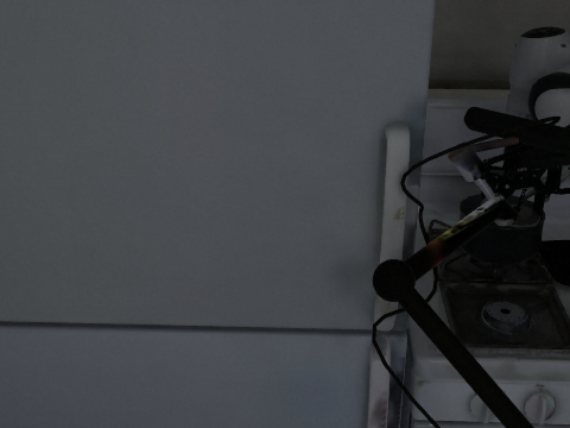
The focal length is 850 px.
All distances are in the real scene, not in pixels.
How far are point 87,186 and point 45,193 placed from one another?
62 mm

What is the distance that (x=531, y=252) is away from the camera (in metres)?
1.645

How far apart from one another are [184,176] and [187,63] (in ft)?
0.531

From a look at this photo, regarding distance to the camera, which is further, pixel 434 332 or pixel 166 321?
pixel 166 321

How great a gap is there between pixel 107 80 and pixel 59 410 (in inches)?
22.36

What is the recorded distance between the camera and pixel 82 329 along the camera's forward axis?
130.8 cm

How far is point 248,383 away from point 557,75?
0.669 metres

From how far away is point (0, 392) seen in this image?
136.4 cm

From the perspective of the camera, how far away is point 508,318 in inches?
60.73

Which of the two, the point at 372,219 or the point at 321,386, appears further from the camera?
the point at 321,386

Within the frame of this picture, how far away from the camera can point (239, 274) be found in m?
1.254

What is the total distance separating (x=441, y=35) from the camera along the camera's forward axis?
1.966 m

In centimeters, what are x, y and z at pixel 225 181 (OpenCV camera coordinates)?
(-8.4, -4.6, 118.9)

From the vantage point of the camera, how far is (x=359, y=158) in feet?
3.833

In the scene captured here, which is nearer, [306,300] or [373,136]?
[373,136]

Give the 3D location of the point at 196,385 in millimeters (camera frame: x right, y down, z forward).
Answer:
(-140, 271, 1346)

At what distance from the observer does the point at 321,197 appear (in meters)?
1.196
